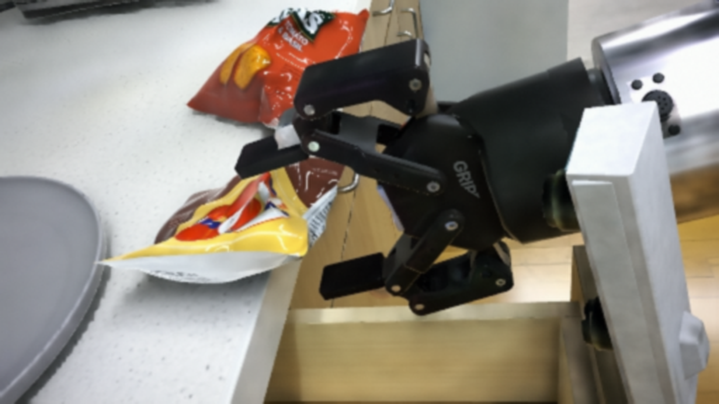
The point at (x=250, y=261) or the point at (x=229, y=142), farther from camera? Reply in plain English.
the point at (x=229, y=142)
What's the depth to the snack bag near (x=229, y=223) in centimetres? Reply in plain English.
Somewhere near 32.6cm.
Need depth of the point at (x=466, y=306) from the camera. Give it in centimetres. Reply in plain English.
That's 38.4cm.
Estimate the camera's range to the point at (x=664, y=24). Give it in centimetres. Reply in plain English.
Around 24.0cm.
